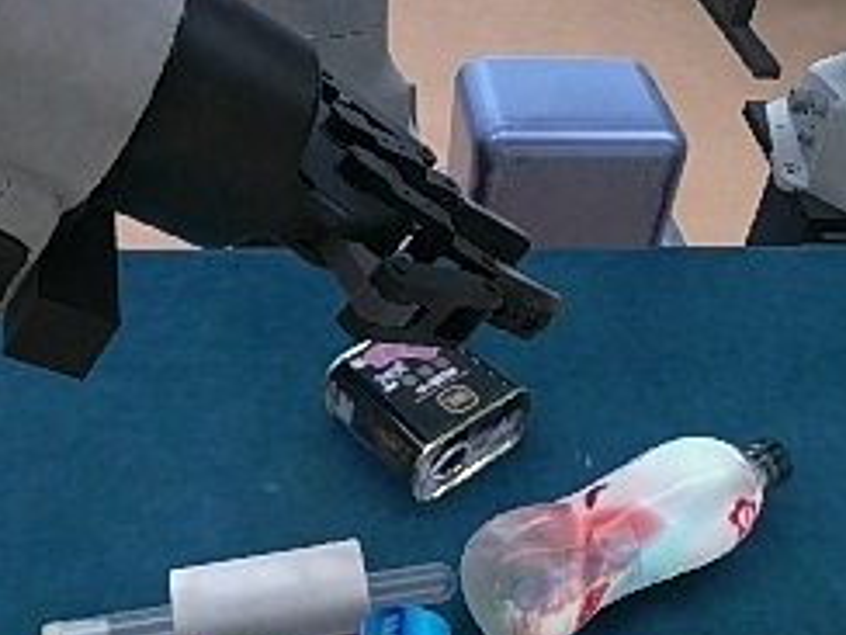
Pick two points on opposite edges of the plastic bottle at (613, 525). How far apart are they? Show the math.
Actual span ≈ 5.9 cm
Endpoints: (593, 484), (643, 586)
Span in pixels = √((643 − 593)² + (586 − 484)²) = 114 px
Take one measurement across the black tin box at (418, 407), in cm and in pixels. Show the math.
Actual span ≈ 9.0 cm
Endpoints: (374, 452), (474, 352)
Span in pixels = √((474 − 374)² + (452 − 352)²) = 141 px
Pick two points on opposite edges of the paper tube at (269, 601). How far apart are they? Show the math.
Actual span ≈ 9.4 cm
Endpoints: (173, 618), (366, 586)
Span in pixels = √((366 − 173)² + (618 − 586)²) = 196 px
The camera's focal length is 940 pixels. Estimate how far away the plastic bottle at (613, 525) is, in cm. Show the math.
Depth = focal length × actual span / span in pixels = 940 × 5.9 / 114 = 48.6 cm
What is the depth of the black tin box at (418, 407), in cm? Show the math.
Depth = focal length × actual span / span in pixels = 940 × 9.0 / 141 = 60.0 cm
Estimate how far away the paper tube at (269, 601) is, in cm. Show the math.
Depth = focal length × actual span / span in pixels = 940 × 9.4 / 196 = 45.1 cm
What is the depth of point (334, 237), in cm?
28.6
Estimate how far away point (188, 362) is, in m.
0.64
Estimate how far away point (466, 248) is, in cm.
32.6
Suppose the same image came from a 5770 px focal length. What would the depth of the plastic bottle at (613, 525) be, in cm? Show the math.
Depth = focal length × actual span / span in pixels = 5770 × 5.9 / 114 = 298.6 cm
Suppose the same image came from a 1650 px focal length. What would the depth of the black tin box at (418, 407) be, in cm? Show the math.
Depth = focal length × actual span / span in pixels = 1650 × 9.0 / 141 = 105.3 cm
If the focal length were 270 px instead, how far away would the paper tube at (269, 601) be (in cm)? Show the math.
Depth = focal length × actual span / span in pixels = 270 × 9.4 / 196 = 12.9 cm
